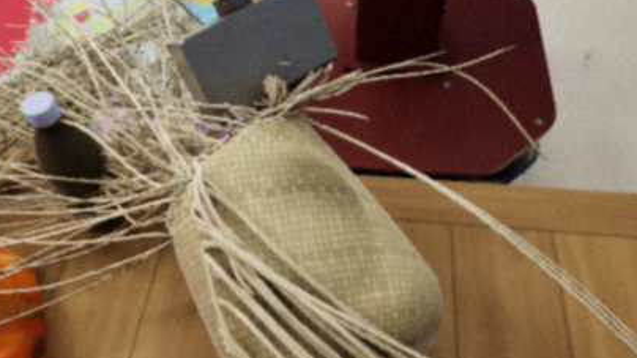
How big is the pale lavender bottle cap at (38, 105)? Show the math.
True span ≈ 3.6 cm
Opposite edges: (31, 94), (51, 124)
Apparent span = sqrt((51 - 31)^2 + (124 - 94)^2) = 36 px
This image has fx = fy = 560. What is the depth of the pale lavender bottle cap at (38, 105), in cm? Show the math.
Distance = focal length * true span / apparent span = 560 * 3.6 / 36 = 56.0 cm
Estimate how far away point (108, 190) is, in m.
0.624
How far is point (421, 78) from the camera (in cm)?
95.4
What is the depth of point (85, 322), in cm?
63.3
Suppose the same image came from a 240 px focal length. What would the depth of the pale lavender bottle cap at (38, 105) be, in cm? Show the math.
Distance = focal length * true span / apparent span = 240 * 3.6 / 36 = 24.0 cm
